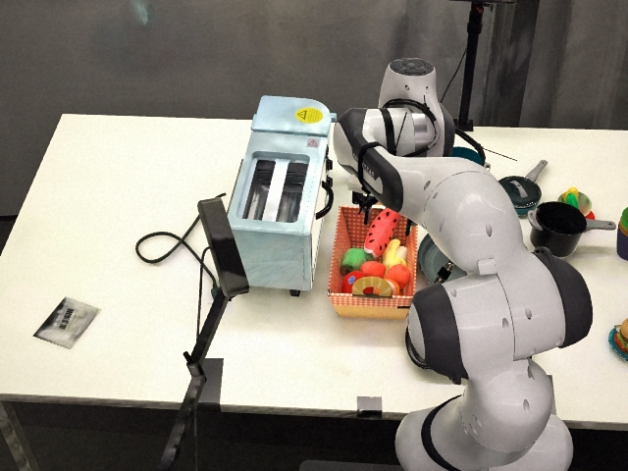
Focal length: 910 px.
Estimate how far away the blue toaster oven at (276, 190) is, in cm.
196.6
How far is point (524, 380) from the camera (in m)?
1.071
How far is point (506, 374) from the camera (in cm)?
107.3
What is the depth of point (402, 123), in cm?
133.7
